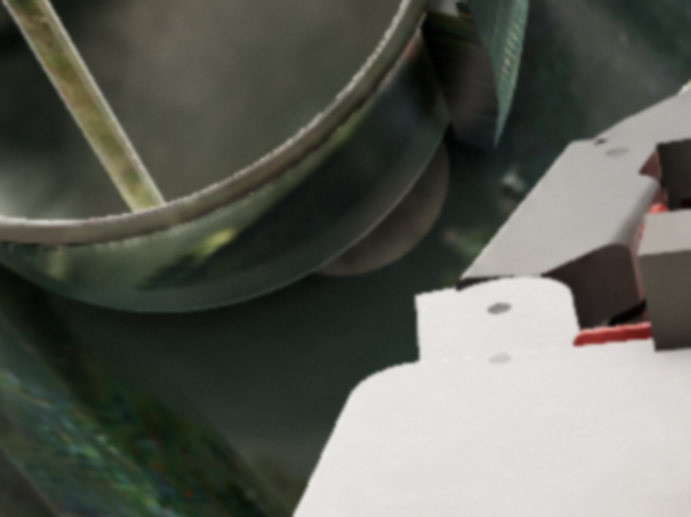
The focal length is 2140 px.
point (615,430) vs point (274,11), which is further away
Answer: point (274,11)
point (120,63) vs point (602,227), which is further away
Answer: point (120,63)
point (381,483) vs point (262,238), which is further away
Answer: point (262,238)
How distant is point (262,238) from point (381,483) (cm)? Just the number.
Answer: 24.5
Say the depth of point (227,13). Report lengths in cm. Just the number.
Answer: 76.7
